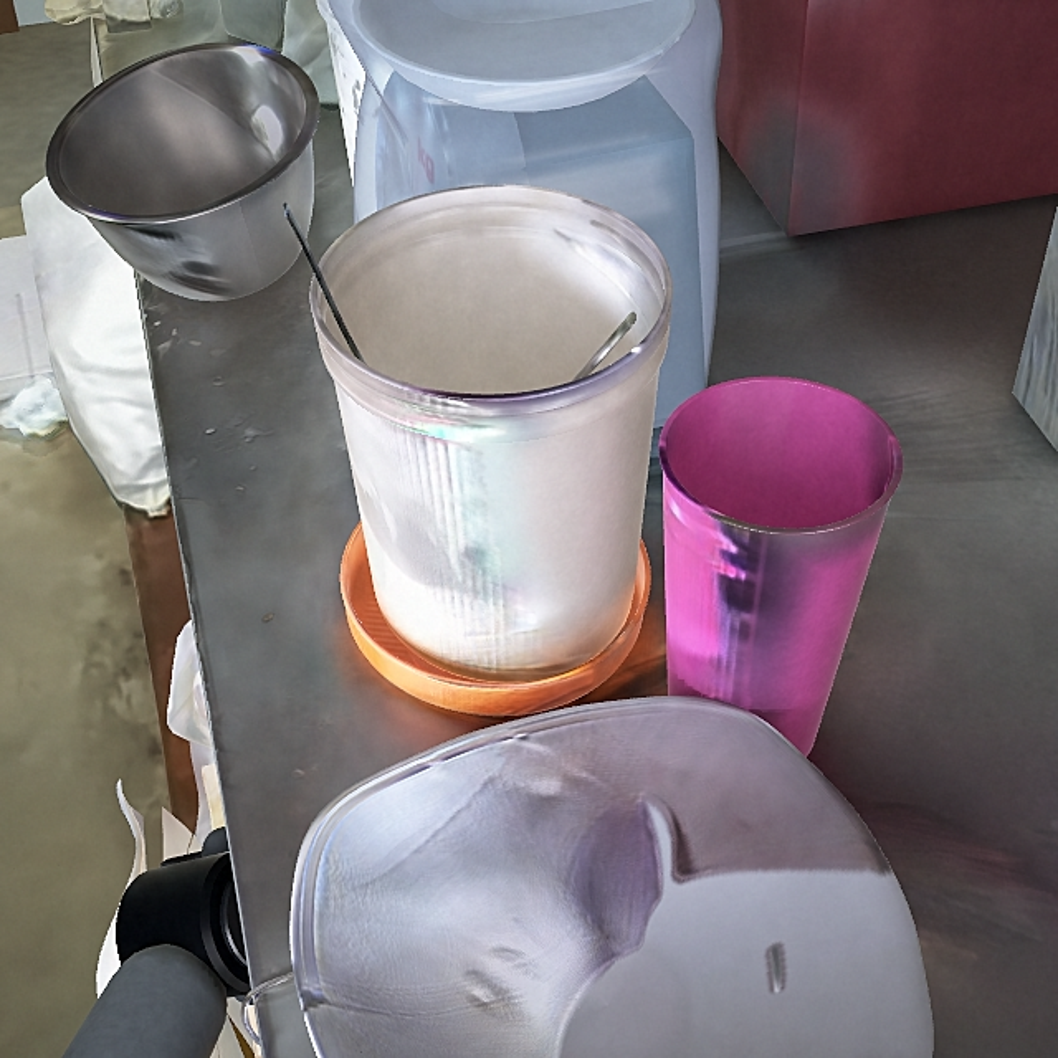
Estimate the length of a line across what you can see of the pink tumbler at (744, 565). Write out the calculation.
Actual size ~ 12.3 cm
Opposite edges: (702, 695), (805, 380)
Size in pixels = sqrt((805 - 702)**2 + (695 - 380)**2) = 331 px
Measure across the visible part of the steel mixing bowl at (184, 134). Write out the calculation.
Actual size ~ 14.0 cm
Opposite edges: (46, 160), (313, 177)
Size in pixels = sqrt((313 - 46)**2 + (177 - 160)**2) = 268 px
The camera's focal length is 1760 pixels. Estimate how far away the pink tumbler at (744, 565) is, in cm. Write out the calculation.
Distance from the camera = focal length * actual size / size in pixels = 1760 * 12.3 / 331 = 65.4 cm
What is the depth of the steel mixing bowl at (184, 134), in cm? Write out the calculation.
Distance from the camera = focal length * actual size / size in pixels = 1760 * 14.0 / 268 = 91.9 cm
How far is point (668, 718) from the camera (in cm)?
65.3
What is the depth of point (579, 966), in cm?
62.6
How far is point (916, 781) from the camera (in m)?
0.690
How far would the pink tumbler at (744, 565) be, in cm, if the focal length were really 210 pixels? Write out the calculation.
Distance from the camera = focal length * actual size / size in pixels = 210 * 12.3 / 331 = 7.8 cm
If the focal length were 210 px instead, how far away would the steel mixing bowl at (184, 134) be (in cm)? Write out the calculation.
Distance from the camera = focal length * actual size / size in pixels = 210 * 14.0 / 268 = 11.0 cm
